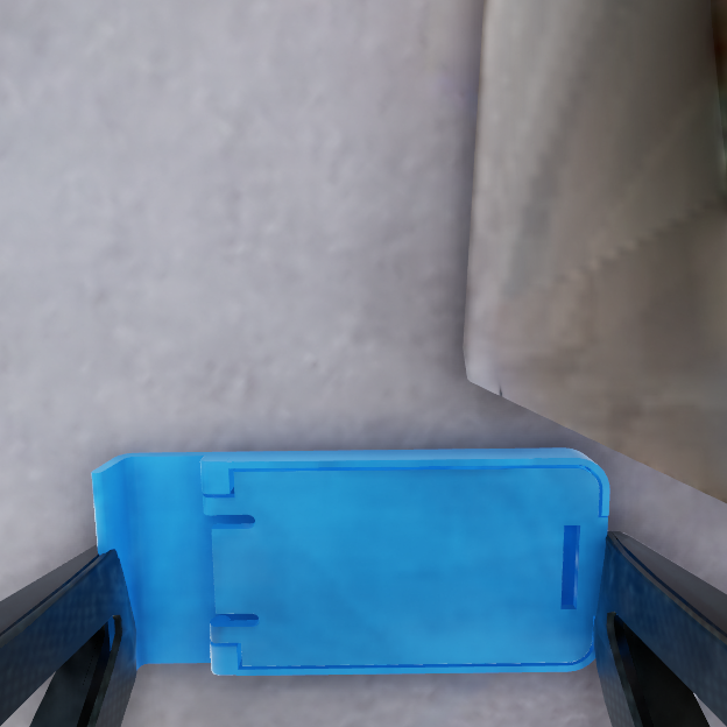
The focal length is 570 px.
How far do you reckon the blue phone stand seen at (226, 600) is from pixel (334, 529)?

roughly 21 mm

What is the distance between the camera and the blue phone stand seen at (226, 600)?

roughly 92 mm

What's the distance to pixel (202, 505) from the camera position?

roughly 93 mm

